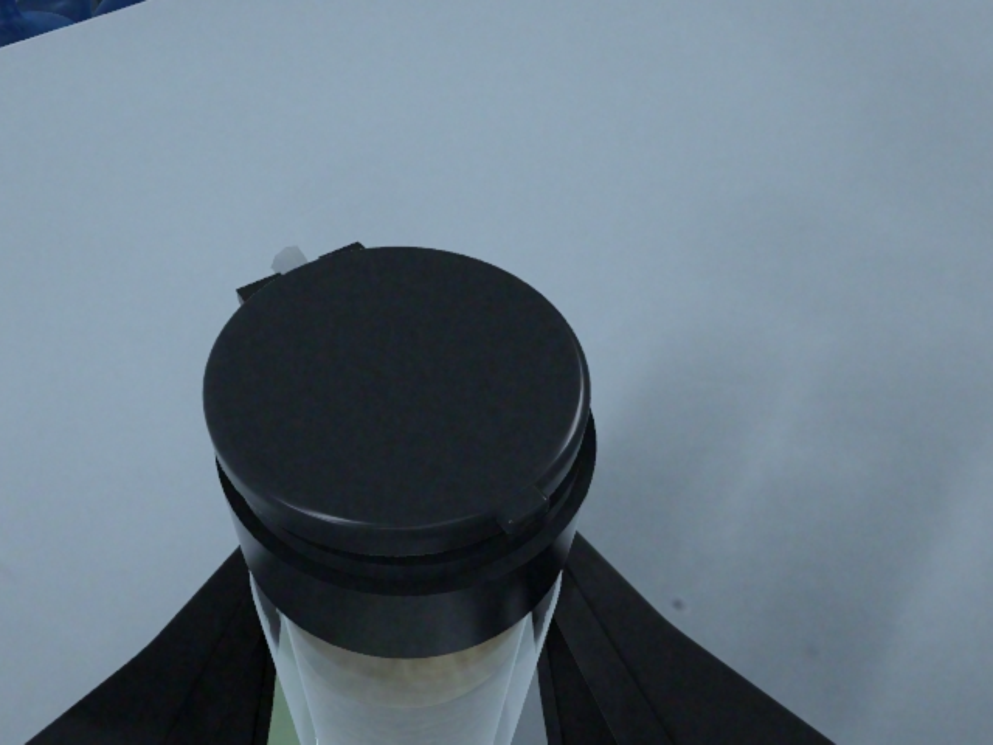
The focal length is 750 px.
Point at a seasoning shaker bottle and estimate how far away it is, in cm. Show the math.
Location: (430, 399)
Edges: (223, 493), (586, 493)
Span in pixels = 586 - 223 = 363 px
True span ≈ 3.3 cm
Distance = focal length * true span / span in pixels = 750 * 3.3 / 363 = 6.8 cm
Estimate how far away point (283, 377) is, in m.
0.069
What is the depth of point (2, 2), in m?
1.285
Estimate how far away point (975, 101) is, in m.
0.384
